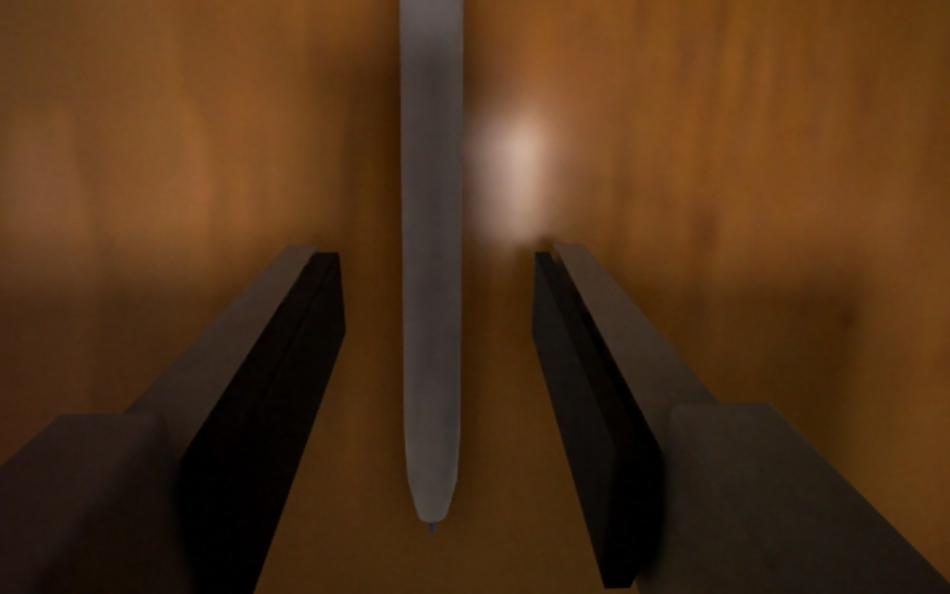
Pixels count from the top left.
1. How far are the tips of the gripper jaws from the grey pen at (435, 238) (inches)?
0.3 inches
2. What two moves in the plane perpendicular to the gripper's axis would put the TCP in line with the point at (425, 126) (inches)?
0.1 inches to the left, 0.8 inches up
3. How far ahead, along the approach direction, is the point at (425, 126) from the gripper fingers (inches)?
0.4 inches
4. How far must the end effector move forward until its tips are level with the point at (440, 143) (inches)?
0.4 inches
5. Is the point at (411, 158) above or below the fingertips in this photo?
above
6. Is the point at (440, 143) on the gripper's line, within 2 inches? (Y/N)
Y
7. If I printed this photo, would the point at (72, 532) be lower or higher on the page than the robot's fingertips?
lower
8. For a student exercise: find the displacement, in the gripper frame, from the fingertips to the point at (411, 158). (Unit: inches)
0.1 inches to the left, 0.7 inches up, 0.4 inches forward
